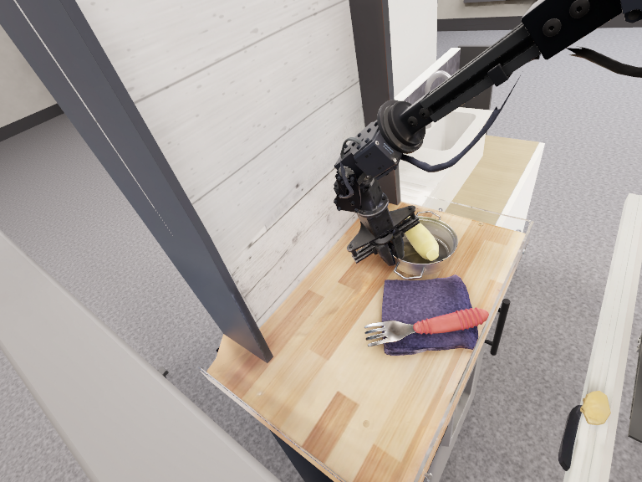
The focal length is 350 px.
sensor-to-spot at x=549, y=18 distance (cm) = 18.8
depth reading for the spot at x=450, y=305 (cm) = 42.4
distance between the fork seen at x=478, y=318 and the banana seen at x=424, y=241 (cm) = 12.8
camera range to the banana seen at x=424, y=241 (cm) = 47.4
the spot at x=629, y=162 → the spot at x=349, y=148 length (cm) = 169.2
